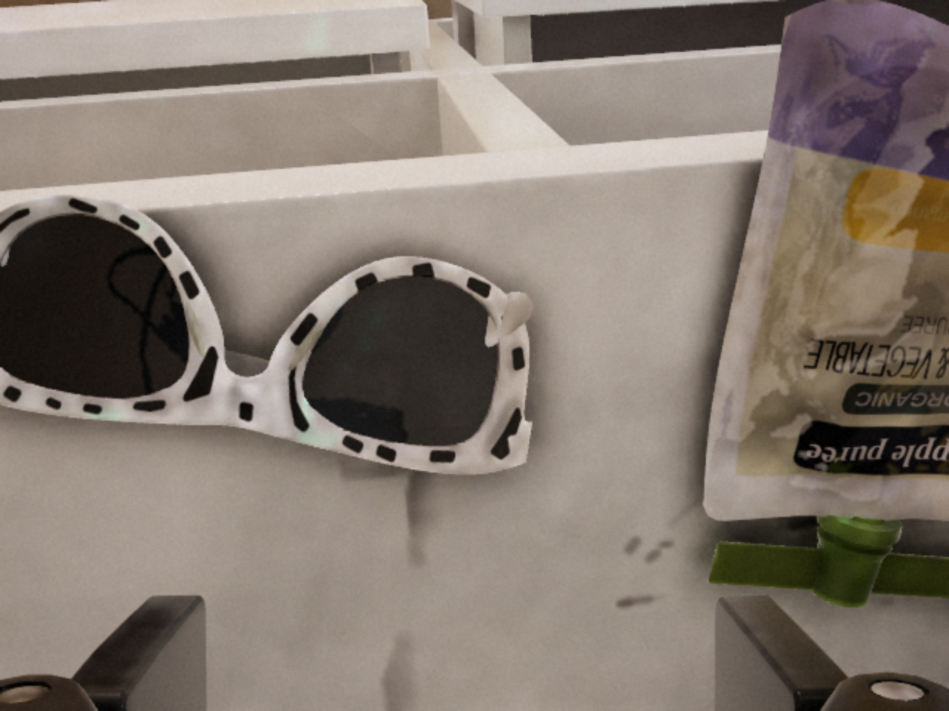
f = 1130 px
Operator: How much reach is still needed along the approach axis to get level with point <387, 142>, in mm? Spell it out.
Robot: two hundred seventy-three millimetres
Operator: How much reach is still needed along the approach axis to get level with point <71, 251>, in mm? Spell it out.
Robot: sixty-eight millimetres
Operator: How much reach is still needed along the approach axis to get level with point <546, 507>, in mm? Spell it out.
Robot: one hundred three millimetres
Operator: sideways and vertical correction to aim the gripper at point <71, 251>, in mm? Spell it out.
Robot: left by seventy-eight millimetres, up by fifty-seven millimetres
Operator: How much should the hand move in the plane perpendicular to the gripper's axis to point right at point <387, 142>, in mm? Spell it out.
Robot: left by thirty-one millimetres, up by one hundred one millimetres
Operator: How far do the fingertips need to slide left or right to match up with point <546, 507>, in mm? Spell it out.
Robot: right by eighteen millimetres
